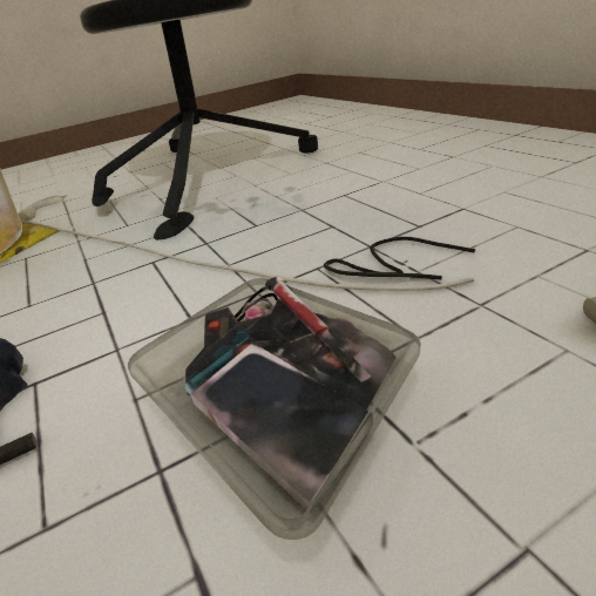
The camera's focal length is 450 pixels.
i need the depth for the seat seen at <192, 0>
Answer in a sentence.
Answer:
Relative to the camera, the seat seen at <192, 0> sits at a depth of 76.7 cm.
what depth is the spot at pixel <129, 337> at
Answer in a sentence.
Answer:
The camera sees the spot at pixel <129, 337> at a depth of 57.6 cm.
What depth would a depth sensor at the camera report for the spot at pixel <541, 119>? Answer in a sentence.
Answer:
The estimated depth of the spot at pixel <541, 119> from the camera is 112.4 cm.
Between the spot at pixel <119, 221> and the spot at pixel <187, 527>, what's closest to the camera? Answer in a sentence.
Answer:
In the depth comparison of the spot at pixel <119, 221> and the spot at pixel <187, 527>, the closer one is the spot at pixel <187, 527>.
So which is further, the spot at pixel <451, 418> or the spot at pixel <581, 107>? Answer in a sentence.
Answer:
Of the spot at pixel <451, 418> and the spot at pixel <581, 107>, the one with the larger depth is the spot at pixel <581, 107>.
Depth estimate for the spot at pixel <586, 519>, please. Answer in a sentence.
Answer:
The photo places the spot at pixel <586, 519> at a depth of 36.0 cm.
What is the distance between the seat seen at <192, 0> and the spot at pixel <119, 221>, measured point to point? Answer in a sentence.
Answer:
distance from the seat seen at <192, 0> to the spot at pixel <119, 221> is roughly 45.7 cm
